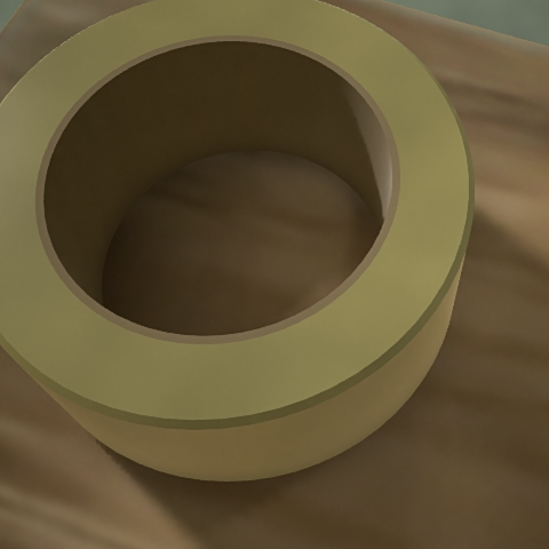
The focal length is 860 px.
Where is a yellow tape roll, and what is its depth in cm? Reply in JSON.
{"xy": [229, 46], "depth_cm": 21.1}
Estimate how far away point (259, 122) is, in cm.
24.0
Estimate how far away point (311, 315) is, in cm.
17.5
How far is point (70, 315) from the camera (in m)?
0.174
